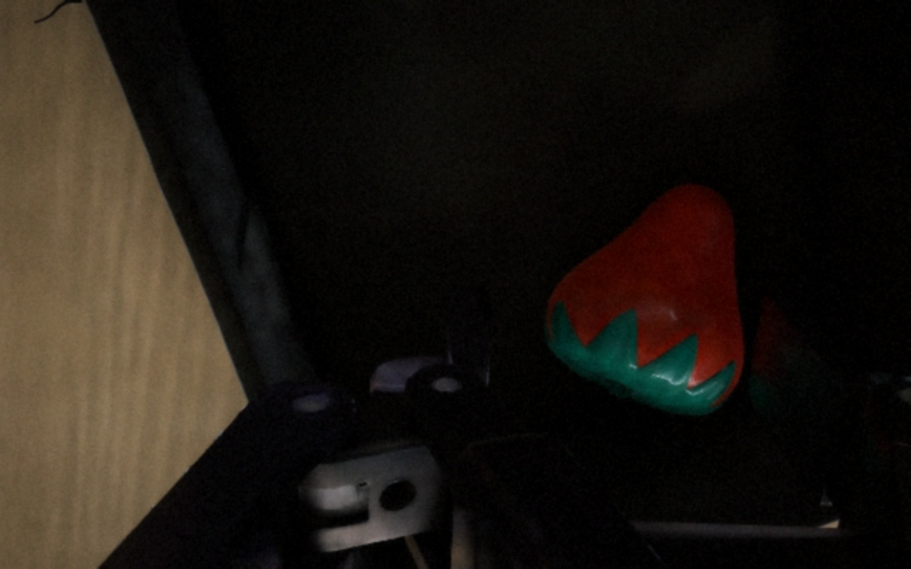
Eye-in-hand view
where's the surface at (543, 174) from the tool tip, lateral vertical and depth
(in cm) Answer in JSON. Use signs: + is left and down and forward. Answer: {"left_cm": 1.2, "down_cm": -2.0, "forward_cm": 4.1}
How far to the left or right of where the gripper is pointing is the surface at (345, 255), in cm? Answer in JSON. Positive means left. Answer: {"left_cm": 5.8}
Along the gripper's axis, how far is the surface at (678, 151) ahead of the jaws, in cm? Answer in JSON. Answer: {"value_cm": 4.8}
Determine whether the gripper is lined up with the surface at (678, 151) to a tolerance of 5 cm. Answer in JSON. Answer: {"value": true}
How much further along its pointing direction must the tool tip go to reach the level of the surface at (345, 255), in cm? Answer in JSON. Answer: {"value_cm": 3.3}
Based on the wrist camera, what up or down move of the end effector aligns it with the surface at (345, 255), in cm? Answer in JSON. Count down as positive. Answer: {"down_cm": -0.3}
